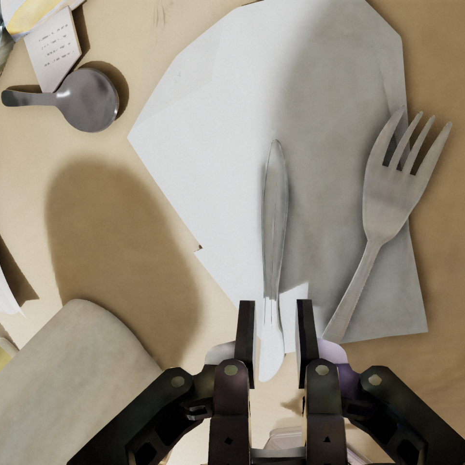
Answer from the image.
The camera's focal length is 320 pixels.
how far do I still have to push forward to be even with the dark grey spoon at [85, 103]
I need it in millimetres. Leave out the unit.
46
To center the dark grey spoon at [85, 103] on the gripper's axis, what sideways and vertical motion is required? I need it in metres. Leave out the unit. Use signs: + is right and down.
-0.104, -0.100
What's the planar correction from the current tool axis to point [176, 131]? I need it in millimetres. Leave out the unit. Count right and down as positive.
-46, -82
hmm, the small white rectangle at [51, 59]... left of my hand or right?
left
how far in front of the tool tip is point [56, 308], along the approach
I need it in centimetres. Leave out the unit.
8.2
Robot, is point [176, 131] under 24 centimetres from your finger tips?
Yes
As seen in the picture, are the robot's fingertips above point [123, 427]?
Yes
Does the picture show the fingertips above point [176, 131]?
No
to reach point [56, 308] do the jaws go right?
No
